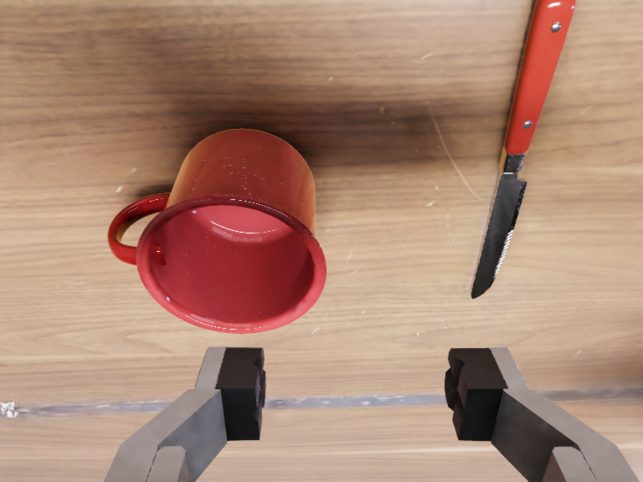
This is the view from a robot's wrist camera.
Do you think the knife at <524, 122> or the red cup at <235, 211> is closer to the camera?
knife

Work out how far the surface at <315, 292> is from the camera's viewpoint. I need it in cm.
24.9

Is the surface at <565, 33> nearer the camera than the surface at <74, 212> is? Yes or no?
Yes.

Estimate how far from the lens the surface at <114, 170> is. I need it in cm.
29.4

